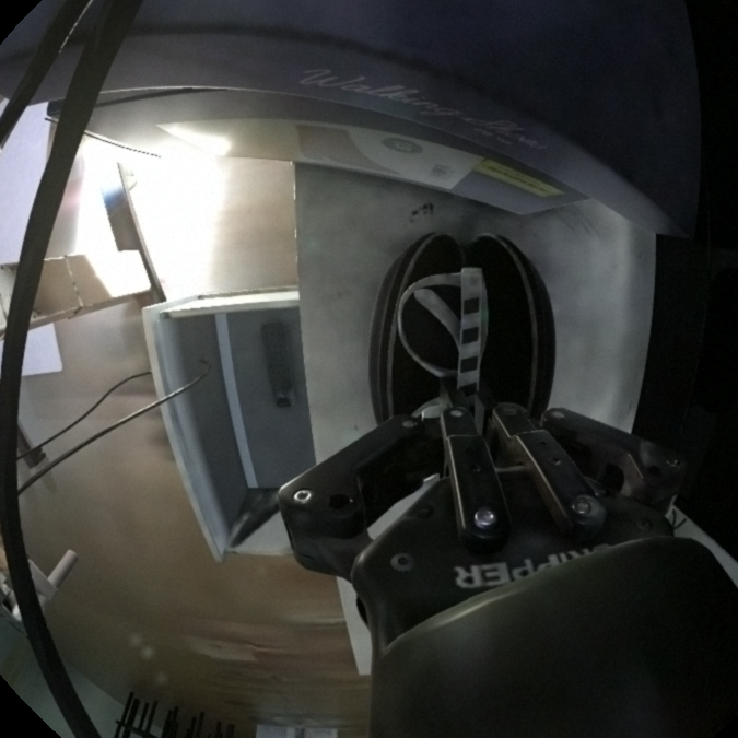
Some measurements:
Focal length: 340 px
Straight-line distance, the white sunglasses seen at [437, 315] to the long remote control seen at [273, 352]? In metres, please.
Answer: Between the white sunglasses seen at [437, 315] and the long remote control seen at [273, 352], the distance is 0.583 metres.
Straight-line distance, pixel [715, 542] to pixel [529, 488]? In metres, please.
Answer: Between pixel [715, 542] and pixel [529, 488], the distance is 0.214 metres.
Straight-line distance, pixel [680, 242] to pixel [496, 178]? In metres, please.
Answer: Between pixel [680, 242] and pixel [496, 178], the distance is 0.157 metres.
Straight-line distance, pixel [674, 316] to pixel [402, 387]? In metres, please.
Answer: Between pixel [674, 316] and pixel [402, 387], the distance is 0.209 metres.
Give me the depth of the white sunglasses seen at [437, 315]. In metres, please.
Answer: The distance between the lens and the white sunglasses seen at [437, 315] is 0.153 metres.
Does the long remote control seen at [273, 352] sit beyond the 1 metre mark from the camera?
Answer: No
